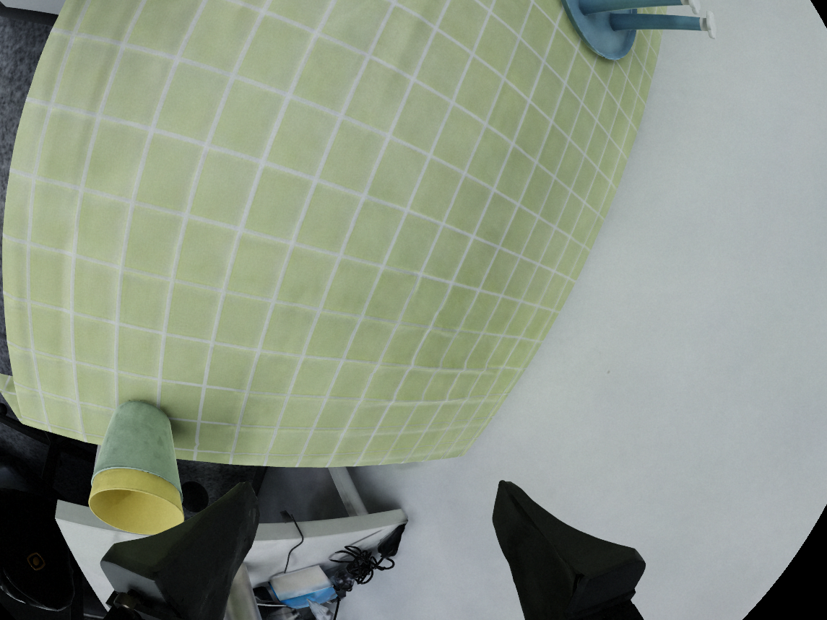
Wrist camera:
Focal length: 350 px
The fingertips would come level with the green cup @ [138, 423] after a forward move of 9.4 cm.
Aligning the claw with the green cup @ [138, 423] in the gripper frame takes 19.0 cm to the left and 3.4 cm down.
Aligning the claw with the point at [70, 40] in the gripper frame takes 19.4 cm to the left and 24.1 cm up.
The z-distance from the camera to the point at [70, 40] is 12.5 cm.
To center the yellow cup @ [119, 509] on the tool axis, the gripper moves 20.7 cm to the left and 10.3 cm down.
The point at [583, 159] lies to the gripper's right.
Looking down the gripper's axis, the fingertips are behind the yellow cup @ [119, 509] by 5.3 cm.
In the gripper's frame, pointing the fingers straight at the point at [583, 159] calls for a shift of 24.4 cm to the right and 20.7 cm up.
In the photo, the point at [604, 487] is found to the right of the gripper.
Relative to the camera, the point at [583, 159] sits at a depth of 35.0 cm.
